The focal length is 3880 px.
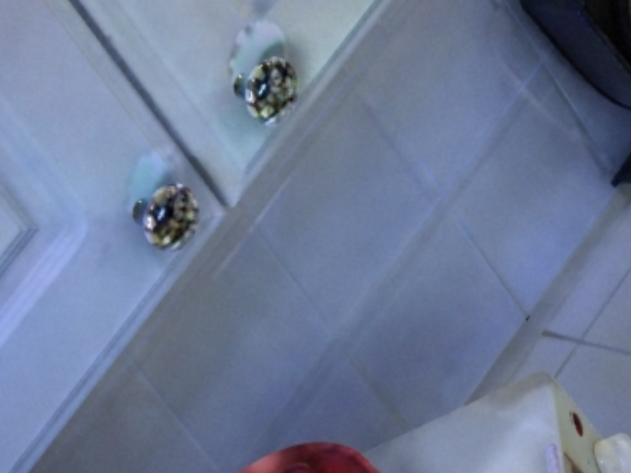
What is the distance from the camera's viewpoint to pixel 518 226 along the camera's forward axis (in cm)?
235.1

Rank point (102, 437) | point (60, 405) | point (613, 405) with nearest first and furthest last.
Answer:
point (60, 405) → point (102, 437) → point (613, 405)

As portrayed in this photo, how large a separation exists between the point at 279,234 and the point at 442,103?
143 mm

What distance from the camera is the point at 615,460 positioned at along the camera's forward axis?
202.9 centimetres

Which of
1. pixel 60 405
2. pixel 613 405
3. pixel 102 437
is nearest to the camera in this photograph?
pixel 60 405

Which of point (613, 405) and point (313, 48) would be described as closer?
point (313, 48)

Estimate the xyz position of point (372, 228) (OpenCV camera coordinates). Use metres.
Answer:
(0.033, -0.005, 2.268)

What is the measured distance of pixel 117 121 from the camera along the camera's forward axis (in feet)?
5.62

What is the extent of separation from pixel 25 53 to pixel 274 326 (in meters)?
0.58

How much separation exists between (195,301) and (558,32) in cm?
29.7

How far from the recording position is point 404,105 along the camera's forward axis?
7.448 feet

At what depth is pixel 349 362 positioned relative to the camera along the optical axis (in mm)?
2271

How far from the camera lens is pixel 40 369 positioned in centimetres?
170.4

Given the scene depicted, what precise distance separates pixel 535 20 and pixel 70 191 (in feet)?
2.19

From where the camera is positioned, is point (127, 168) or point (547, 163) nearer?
point (127, 168)

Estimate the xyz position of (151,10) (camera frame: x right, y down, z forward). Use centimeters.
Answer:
(-7.2, -10.0, 171.6)

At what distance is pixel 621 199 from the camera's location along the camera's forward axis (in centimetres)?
240.9

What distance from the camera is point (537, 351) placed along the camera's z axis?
2357 millimetres

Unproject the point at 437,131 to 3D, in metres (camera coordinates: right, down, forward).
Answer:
(0.072, -0.062, 2.292)

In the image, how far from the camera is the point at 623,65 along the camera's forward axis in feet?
7.56

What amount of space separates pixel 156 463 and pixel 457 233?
0.838ft

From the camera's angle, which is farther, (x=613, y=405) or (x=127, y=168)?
(x=613, y=405)
